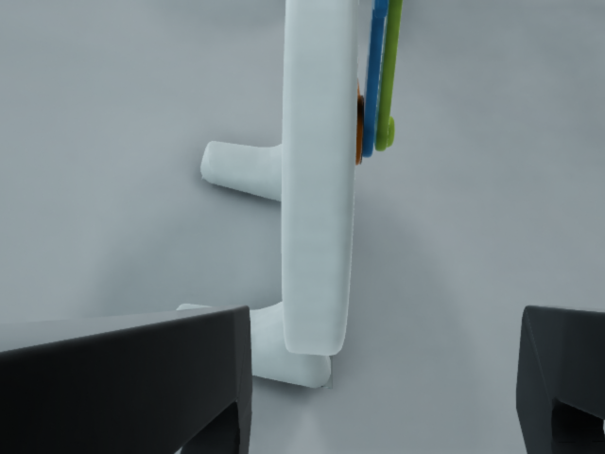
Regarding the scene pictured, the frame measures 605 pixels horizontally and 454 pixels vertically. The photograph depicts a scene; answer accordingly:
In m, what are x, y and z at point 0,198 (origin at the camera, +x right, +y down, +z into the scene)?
(-0.069, -0.007, 0.178)

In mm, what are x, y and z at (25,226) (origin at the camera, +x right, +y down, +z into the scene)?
(-62, 0, 175)

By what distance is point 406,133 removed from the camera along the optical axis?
251mm

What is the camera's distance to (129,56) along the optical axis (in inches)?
9.10

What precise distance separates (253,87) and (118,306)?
0.10 metres

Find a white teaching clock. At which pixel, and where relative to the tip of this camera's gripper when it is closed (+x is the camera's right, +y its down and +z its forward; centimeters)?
[302,176], offset (-1.0, -2.4, 2.0)

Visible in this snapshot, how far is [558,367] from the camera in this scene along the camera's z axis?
0.265ft

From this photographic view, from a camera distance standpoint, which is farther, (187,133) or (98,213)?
(187,133)

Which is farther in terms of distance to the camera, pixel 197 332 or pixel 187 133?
pixel 187 133

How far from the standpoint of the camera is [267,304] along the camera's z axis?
0.18 m

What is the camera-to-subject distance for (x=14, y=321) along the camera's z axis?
0.16m

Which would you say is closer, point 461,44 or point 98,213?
point 98,213

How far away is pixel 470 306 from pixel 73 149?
111mm

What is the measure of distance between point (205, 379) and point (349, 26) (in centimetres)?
7.0

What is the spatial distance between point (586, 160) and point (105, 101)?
172 millimetres

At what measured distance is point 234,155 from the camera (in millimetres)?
202

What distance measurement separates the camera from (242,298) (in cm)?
18.0

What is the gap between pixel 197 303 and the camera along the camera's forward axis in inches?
6.90
